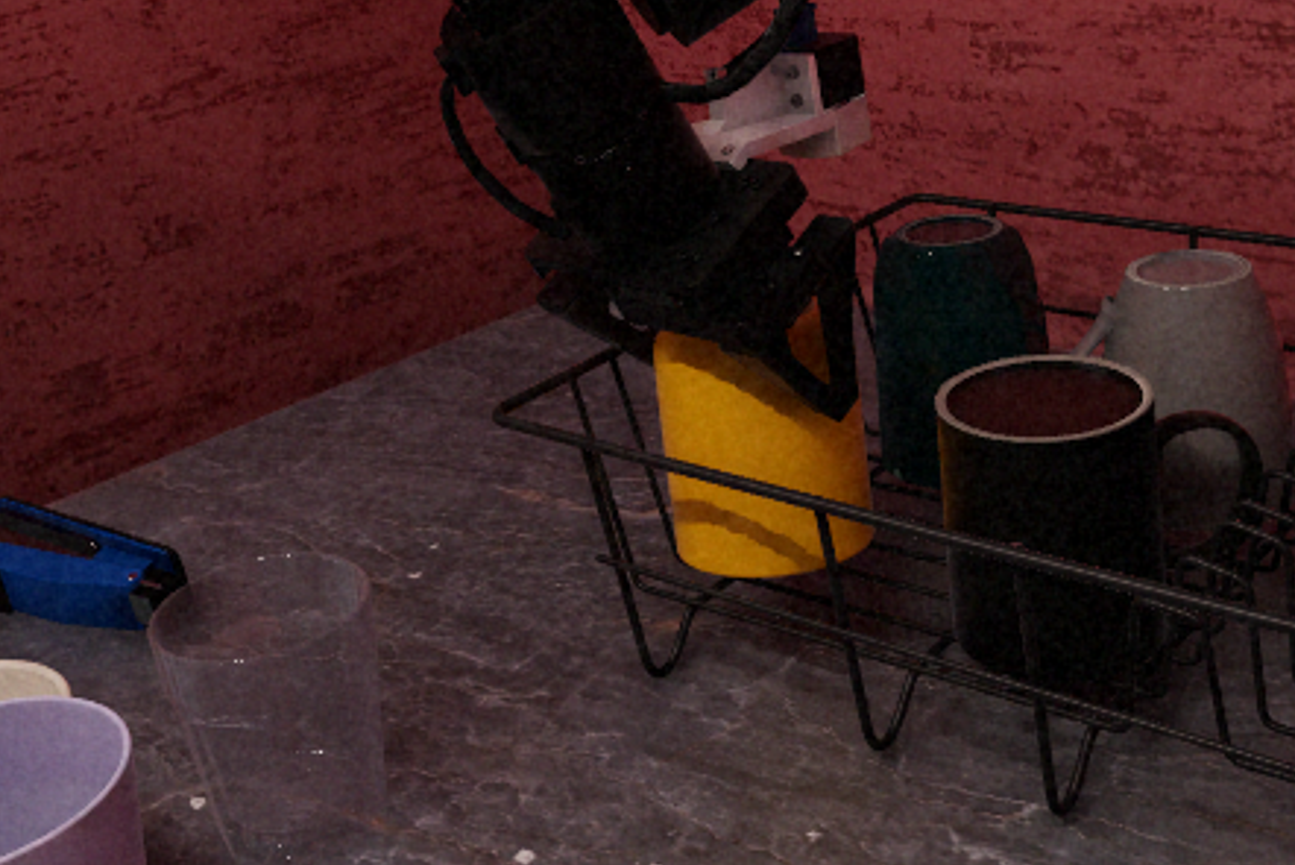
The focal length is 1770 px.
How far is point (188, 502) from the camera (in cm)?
97.0
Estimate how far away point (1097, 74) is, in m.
0.984
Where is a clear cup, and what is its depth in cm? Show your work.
Location: (291, 801)
Opposite edges: (243, 560), (332, 855)
Apparent size = sqrt((332 - 243)^2 + (855 - 560)^2) = 308 px
Actual size ≈ 11.5 cm
Distance from the camera = focal length * actual size / apparent size = 1770 * 11.5 / 308 = 66.1 cm
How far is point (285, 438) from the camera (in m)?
1.042
